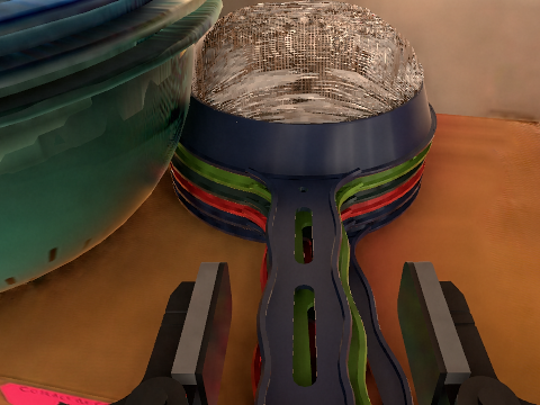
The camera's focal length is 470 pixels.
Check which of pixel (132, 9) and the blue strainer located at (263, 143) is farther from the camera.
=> The blue strainer located at (263, 143).
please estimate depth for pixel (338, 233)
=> ~17.5 cm.
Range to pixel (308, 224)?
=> ~19.7 cm.
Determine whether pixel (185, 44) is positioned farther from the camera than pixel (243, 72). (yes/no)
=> No.
